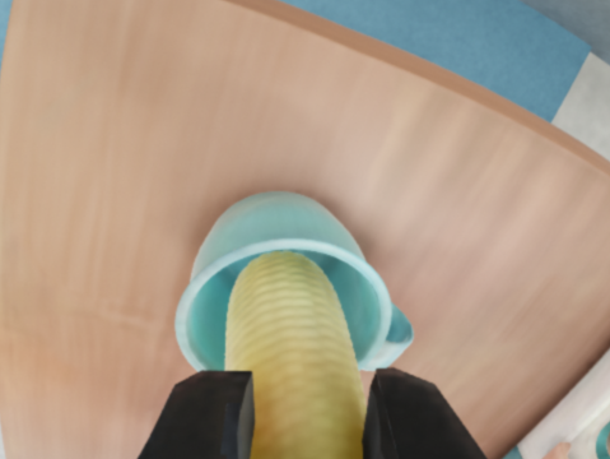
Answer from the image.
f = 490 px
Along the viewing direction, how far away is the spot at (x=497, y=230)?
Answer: 17.4 cm
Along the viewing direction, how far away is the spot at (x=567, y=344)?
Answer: 21.8 cm
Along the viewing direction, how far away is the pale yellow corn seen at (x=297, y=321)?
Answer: 11.1 cm
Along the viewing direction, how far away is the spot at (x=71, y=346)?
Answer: 18.0 cm
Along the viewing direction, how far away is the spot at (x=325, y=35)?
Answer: 13.2 cm
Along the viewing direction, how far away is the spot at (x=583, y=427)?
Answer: 21.8 cm
